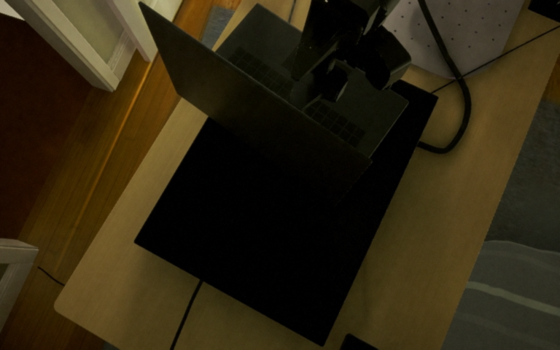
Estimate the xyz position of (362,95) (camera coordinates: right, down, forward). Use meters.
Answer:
(0.147, -0.142, 0.698)

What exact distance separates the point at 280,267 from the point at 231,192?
151 millimetres

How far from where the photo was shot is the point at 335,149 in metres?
0.457

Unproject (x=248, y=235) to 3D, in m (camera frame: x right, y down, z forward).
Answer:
(-0.053, 0.102, 0.657)

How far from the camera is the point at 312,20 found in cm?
39.4

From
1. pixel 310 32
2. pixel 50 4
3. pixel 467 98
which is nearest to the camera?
pixel 310 32

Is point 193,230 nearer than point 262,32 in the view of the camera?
Yes

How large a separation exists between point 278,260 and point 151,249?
0.694 ft

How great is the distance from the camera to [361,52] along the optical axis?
1.554 feet

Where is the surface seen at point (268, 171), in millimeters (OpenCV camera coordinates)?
(-20, -6, 682)

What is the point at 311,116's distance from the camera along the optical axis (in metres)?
0.689

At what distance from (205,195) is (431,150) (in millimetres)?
432

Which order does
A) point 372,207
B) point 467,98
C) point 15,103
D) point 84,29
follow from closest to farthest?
point 372,207, point 467,98, point 84,29, point 15,103

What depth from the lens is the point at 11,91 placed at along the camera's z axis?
1.847m

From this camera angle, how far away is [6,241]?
156.1 centimetres

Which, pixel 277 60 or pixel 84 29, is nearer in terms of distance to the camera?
pixel 277 60

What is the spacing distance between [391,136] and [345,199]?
0.141 m

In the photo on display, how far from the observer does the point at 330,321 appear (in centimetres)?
62.7

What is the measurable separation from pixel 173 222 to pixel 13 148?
1535 mm

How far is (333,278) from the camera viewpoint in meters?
0.641

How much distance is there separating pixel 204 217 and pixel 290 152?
20.2 centimetres

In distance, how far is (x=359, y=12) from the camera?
15.01 inches

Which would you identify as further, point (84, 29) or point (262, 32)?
point (84, 29)
